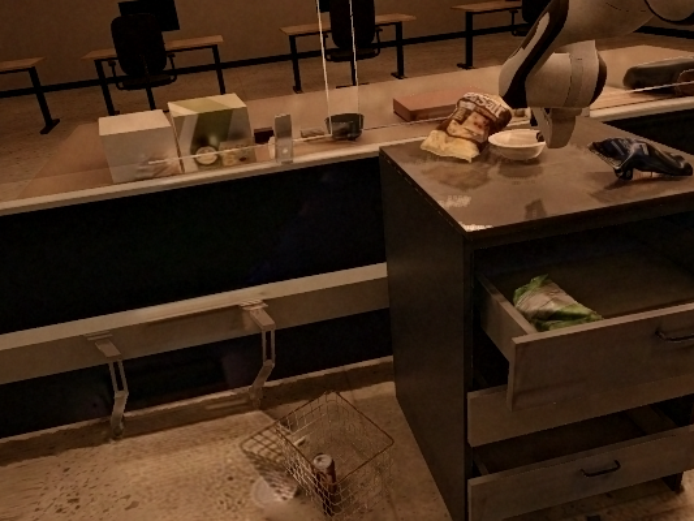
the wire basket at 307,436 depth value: 1.79 m
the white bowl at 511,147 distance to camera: 1.37 m
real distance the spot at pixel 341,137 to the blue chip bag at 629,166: 1.11 m
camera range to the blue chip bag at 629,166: 1.19 m
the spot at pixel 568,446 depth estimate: 1.56 m
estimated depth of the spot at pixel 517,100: 1.06 m
